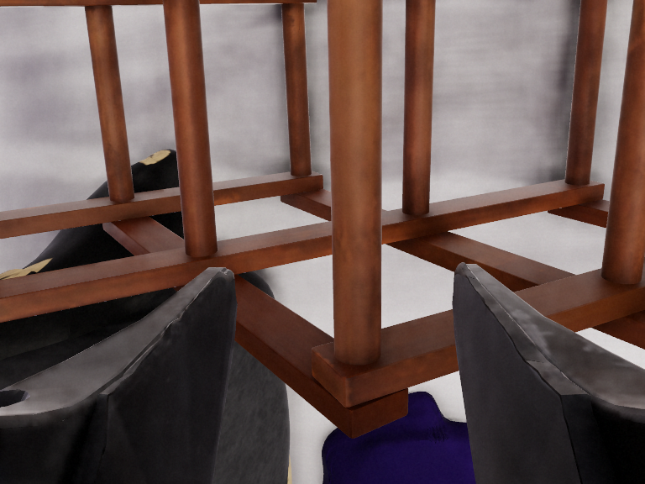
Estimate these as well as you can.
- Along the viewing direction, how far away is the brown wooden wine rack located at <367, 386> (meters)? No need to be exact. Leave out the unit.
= 0.17
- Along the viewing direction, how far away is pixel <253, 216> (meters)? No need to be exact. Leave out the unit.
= 0.42
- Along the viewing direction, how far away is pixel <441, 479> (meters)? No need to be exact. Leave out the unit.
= 0.42
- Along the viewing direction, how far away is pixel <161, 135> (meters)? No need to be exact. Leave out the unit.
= 0.42
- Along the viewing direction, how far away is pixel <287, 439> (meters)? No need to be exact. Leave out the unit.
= 0.41
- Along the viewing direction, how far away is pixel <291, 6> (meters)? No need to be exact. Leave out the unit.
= 0.35
